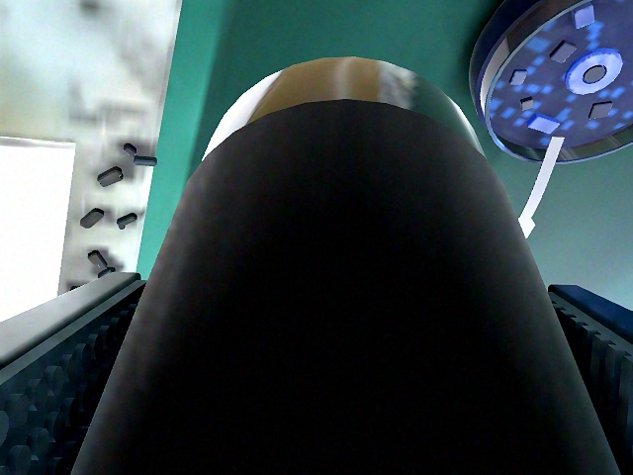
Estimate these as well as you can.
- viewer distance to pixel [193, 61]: 19 centimeters
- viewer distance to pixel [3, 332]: 7 centimeters
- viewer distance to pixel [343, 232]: 7 centimeters
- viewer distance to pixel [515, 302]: 7 centimeters
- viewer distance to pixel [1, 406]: 6 centimeters
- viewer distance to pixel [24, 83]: 17 centimeters
